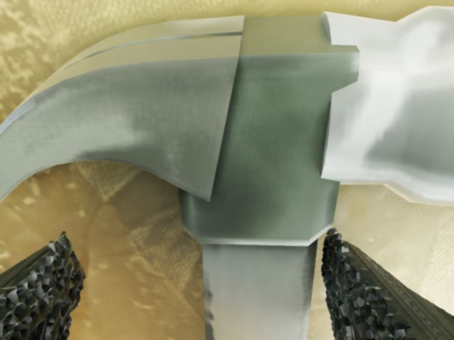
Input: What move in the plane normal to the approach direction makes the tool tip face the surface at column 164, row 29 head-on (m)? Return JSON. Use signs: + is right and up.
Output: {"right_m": -0.01, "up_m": 0.06}
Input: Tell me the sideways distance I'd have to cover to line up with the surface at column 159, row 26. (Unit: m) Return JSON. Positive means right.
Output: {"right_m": -0.01}
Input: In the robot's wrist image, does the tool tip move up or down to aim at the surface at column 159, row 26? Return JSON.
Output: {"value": "up"}
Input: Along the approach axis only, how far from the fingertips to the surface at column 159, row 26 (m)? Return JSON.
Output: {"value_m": 0.01}
